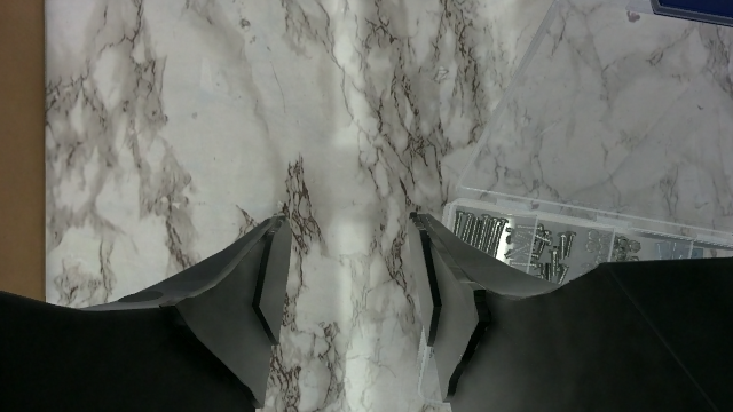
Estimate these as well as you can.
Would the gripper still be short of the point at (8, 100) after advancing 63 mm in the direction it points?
Yes
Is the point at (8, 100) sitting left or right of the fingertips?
Left
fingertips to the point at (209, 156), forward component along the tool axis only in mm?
117 mm
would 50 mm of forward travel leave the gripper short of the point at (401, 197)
Yes
